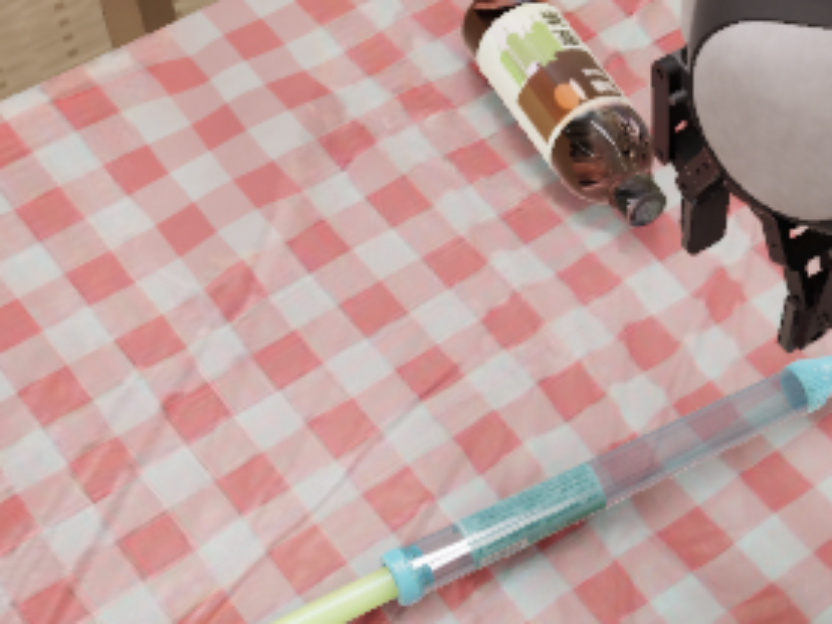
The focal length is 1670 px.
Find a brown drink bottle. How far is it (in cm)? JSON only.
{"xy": [538, 46], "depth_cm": 107.4}
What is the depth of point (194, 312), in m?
1.017
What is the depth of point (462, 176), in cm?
109.4
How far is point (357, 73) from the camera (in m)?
1.148
